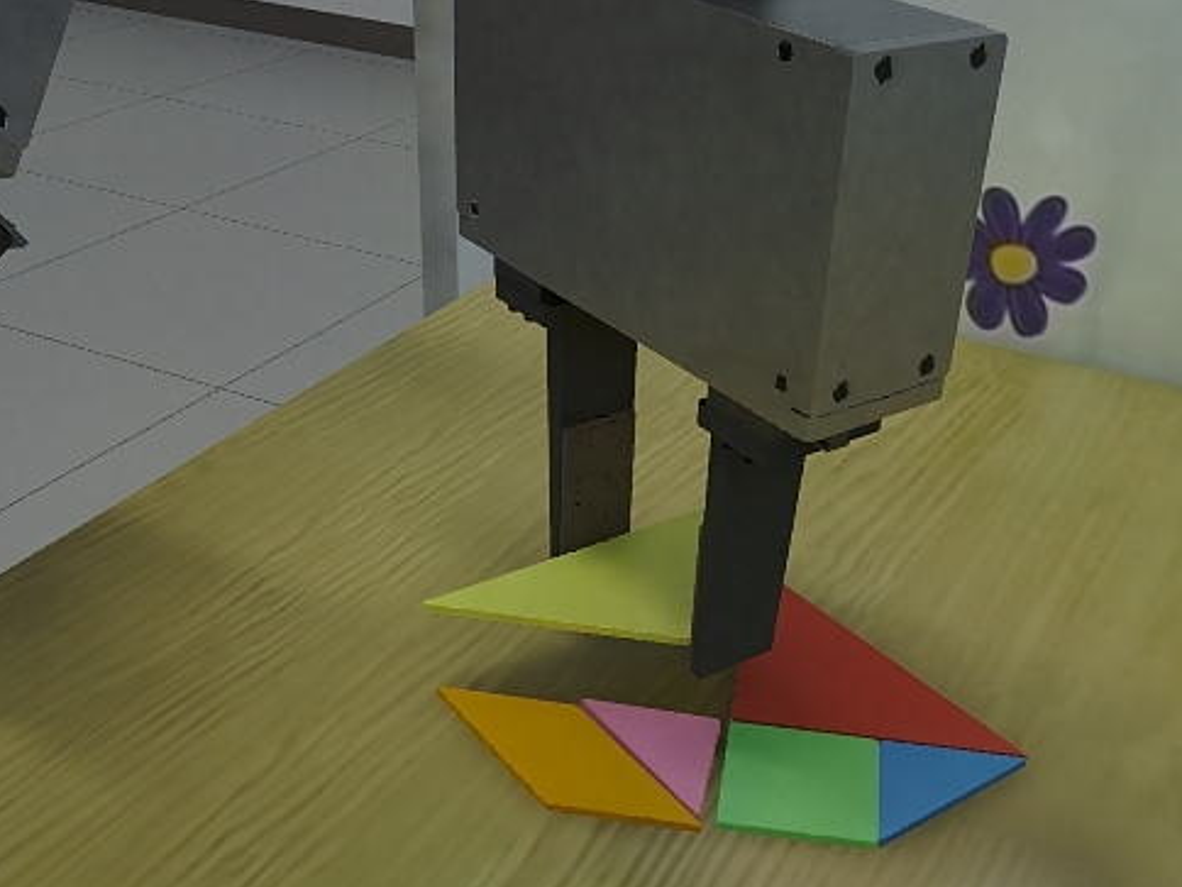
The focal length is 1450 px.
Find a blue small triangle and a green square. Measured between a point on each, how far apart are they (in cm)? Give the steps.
Blue small triangle: pixel (909, 795), depth ≈ 38.8 cm
Green square: pixel (841, 790), depth ≈ 38.9 cm
Offset in the image plane ≈ 1.8 cm
Depth offset = 38.9 - 38.8 = 0.1 cm
Straight-line distance = √(offset in the image plane² + depth offset²) = √(1.8² + 0.1²) = 1.8 cm
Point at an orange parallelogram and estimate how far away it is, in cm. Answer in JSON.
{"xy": [567, 751], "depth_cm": 39.7}
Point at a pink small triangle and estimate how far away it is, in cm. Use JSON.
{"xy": [687, 763], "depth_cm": 39.5}
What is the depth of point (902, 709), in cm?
42.0
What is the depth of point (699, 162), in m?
0.315
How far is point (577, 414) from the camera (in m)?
0.413
